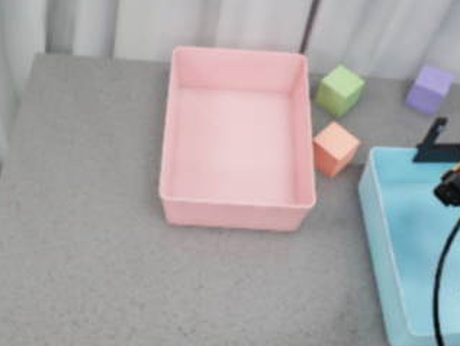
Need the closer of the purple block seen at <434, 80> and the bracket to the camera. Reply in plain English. It looks like the bracket is nearer.
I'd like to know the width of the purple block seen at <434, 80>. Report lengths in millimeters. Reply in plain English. Maybe 63 mm.
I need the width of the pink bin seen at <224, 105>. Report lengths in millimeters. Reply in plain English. About 255 mm across.
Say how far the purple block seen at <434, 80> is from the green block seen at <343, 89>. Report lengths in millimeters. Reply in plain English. Straight line: 183 mm.
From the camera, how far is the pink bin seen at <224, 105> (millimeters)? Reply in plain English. It's roughly 1055 mm from the lens.
